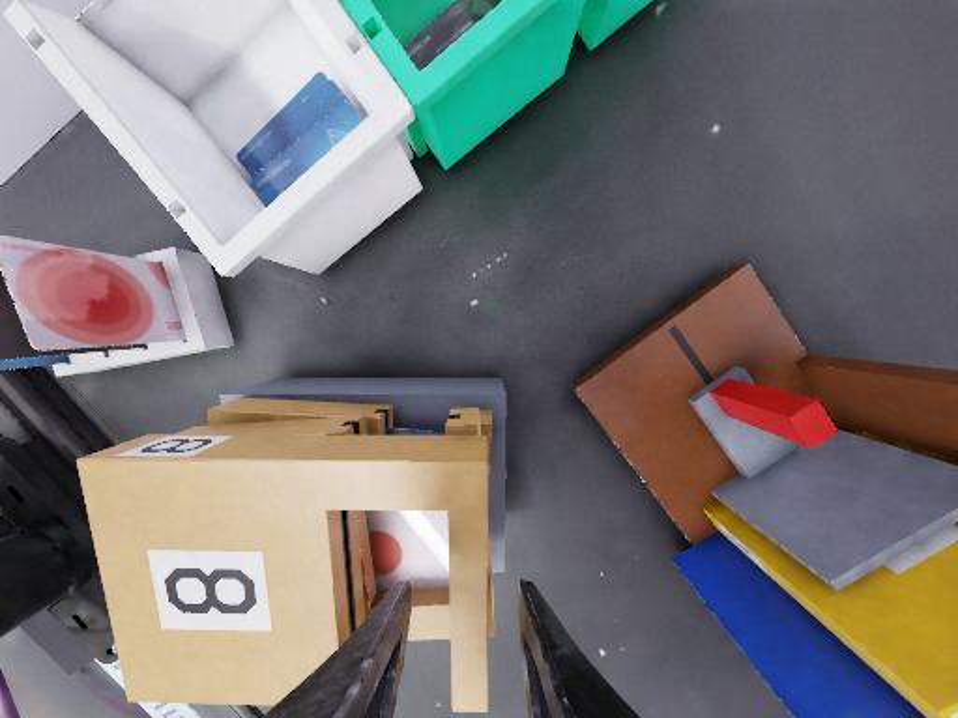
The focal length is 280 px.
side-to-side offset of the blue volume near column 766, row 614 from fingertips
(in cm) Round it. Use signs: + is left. -18
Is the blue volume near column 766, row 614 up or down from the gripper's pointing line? down
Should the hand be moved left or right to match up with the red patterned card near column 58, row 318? left
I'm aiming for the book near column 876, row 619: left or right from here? right
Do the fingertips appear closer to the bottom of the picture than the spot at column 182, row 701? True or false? False
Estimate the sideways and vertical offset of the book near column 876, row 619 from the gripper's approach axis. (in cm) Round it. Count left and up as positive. [-19, -3]
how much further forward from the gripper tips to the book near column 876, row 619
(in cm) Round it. 2
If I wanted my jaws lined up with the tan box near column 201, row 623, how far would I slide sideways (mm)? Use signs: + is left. 108
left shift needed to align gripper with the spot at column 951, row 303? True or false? False
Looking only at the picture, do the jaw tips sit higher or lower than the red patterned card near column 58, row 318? Lower
